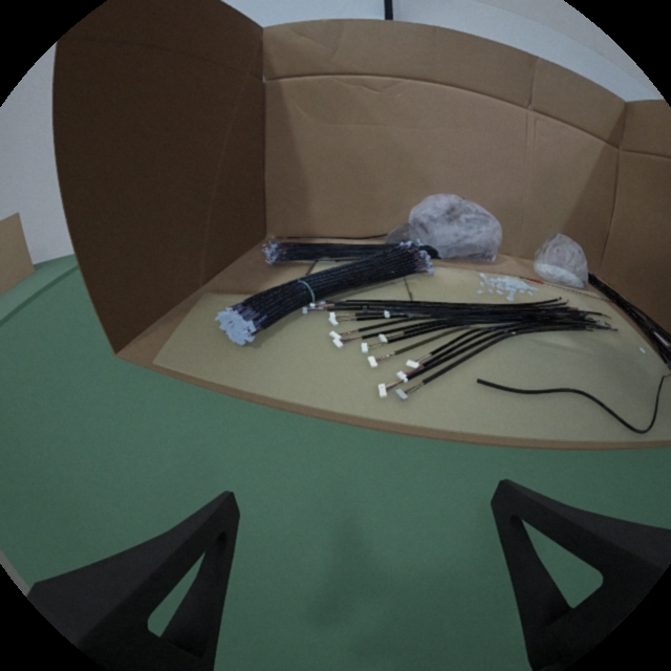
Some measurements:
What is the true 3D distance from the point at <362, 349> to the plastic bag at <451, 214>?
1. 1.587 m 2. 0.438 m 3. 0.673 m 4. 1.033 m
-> 2
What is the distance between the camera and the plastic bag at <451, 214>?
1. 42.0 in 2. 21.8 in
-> 2
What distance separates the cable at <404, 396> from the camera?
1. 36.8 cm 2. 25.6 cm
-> 2
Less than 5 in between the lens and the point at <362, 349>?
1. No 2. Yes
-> 1
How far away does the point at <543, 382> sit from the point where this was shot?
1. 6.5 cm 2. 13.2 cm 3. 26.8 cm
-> 3
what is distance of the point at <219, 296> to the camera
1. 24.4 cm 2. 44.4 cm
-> 2
